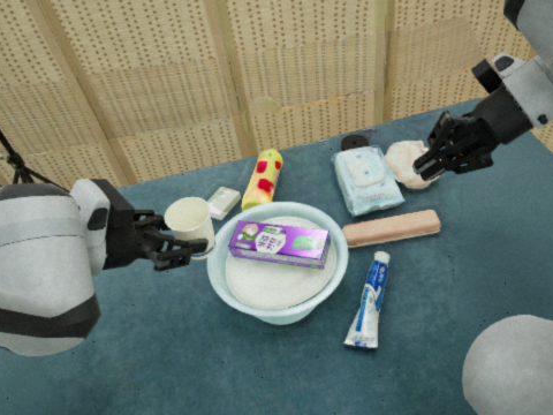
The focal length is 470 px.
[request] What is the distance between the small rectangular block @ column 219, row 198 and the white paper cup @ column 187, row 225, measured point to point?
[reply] about 26.8 cm
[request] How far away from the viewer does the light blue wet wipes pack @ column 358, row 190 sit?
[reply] about 98.0 cm
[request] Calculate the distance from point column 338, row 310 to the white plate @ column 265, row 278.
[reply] about 14.6 cm
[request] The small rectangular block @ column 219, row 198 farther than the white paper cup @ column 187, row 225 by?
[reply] about 26.2 cm
